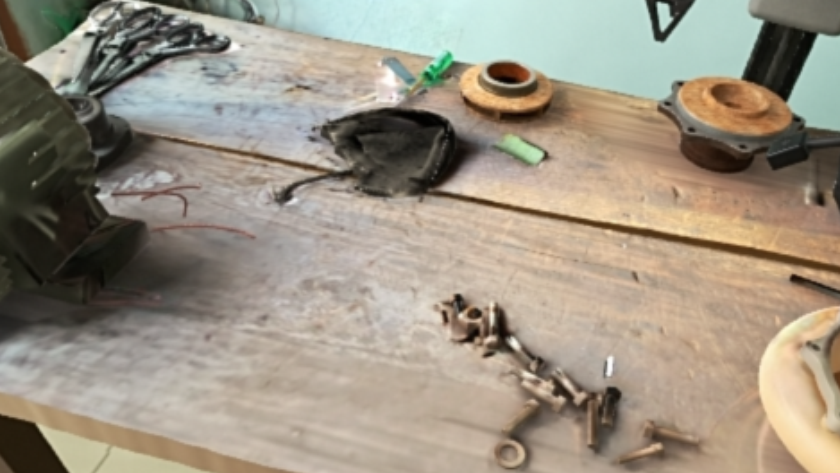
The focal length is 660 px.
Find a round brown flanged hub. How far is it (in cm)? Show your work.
Pixel: (701, 113)
Endpoints: (679, 147), (763, 87)
Size in the image = sqrt((763 - 679)^2 + (147 - 87)^2) = 103 px
True size: about 13.8 cm
Distance from the camera = focal length * true size / size in the image = 660 * 13.8 / 103 = 88.4 cm
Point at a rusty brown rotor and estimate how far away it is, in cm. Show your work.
Pixel: (495, 88)
Endpoints: (460, 91), (553, 91)
Size in the image = 553 - 460 = 93 px
True size: about 14.1 cm
Distance from the camera = focal length * true size / size in the image = 660 * 14.1 / 93 = 100.1 cm
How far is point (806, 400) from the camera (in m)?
0.532
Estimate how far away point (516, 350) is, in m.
0.656
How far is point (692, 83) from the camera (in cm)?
92.6
